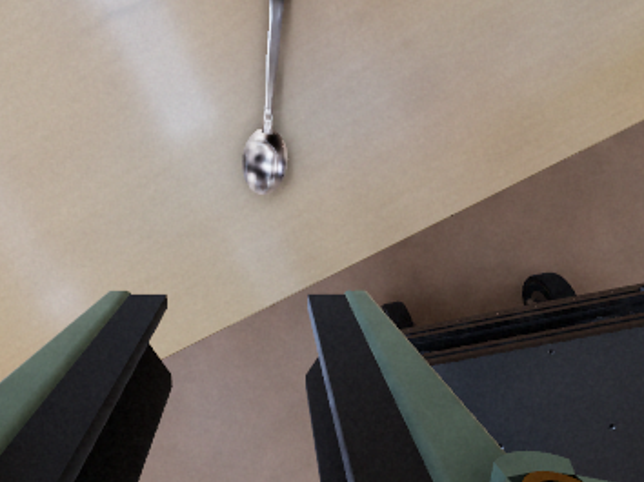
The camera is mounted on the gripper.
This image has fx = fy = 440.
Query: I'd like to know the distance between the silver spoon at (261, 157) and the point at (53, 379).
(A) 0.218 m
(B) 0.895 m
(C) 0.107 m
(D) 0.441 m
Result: A
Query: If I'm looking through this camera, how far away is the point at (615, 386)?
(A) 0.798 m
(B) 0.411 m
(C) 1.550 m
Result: A
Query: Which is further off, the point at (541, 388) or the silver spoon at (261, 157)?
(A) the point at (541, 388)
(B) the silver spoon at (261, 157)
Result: A
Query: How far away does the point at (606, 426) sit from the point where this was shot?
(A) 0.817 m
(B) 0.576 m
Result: A
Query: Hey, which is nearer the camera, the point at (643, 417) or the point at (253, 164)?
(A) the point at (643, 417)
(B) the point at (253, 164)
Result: B
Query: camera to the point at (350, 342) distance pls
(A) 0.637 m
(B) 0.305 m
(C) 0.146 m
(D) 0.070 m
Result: D
